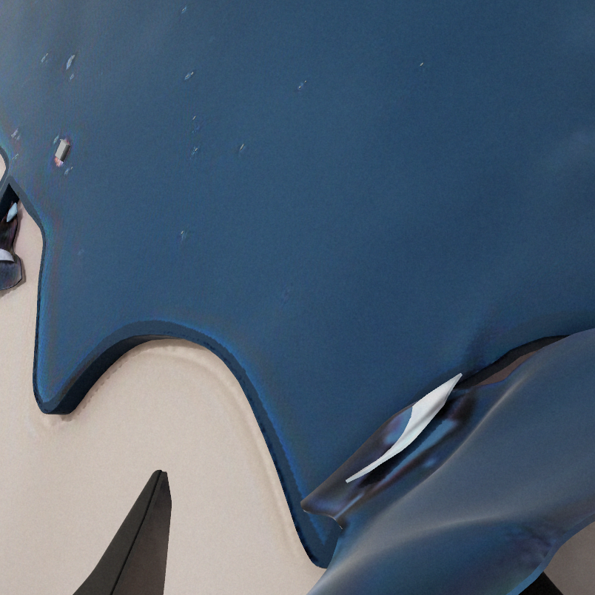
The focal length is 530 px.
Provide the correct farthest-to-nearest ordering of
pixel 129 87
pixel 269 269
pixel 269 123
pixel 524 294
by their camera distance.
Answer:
pixel 129 87 > pixel 269 123 > pixel 269 269 > pixel 524 294

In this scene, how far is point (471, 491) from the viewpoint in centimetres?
11.2

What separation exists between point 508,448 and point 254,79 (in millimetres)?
241

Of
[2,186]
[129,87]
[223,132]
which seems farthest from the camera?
[2,186]

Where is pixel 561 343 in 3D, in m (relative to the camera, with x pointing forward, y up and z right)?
(0.162, -0.014, 0.081)

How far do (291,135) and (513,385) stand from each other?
16.6cm

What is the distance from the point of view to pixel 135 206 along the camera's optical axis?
1.102ft

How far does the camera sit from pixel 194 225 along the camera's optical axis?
0.298 metres

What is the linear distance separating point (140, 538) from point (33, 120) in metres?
0.436

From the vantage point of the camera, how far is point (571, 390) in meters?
0.131

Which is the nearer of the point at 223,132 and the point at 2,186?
the point at 223,132

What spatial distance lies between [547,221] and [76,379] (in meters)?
0.279

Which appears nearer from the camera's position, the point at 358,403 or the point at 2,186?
the point at 358,403

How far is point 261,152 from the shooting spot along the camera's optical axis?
10.94 inches

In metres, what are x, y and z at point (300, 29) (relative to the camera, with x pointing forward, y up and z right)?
(0.281, 0.140, 0.002)

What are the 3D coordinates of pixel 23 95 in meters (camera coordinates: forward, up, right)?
(0.477, 0.178, -0.240)

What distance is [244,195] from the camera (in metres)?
0.279

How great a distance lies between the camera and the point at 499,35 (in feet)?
0.689

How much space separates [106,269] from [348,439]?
204mm

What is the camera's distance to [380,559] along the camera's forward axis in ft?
0.307

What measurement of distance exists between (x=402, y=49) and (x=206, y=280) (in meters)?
0.146

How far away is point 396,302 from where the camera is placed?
0.695ft

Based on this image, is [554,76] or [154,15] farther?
[154,15]
